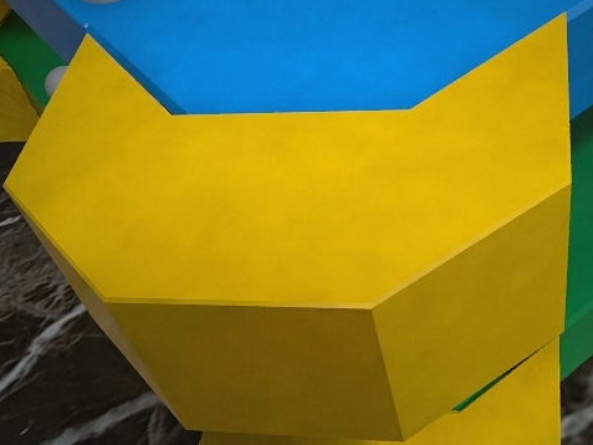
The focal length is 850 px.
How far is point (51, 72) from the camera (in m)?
0.193
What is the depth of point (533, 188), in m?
0.069
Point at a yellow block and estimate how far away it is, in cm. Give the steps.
Position in the image: (433, 236)
Edges: (44, 247), (569, 222)
Apparent size = √((569 − 44)² + (247 − 222)²) = 526 px
Physical size ≈ 4.5 cm
Distance = focal length × physical size ÷ apparent size = 850 × 4.5 ÷ 526 = 7.3 cm
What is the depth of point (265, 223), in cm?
7.1
